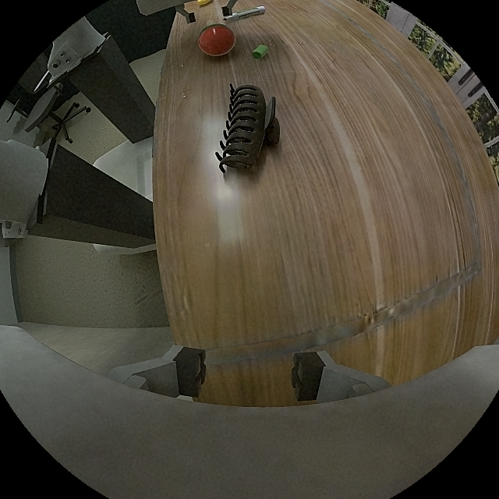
**Question:** fingertips to the colourful maraca seen at (223, 34), full move in tool frame pls
Give it in centimeters. Number only. Count right and down and forward as positive.
**Answer:** [-3.6, -34.9, 5.1]

**Question:** State the lateral offset of the surface at (262, 262) with respect to the gripper tips. Give it in centimeters. Number only. Use signs: + is right.
**Answer:** 1.1

**Question:** Tell me how much farther the gripper must advance to line up with the surface at (369, 308). Give it in centimeters. Number only.
**Answer:** 9.4

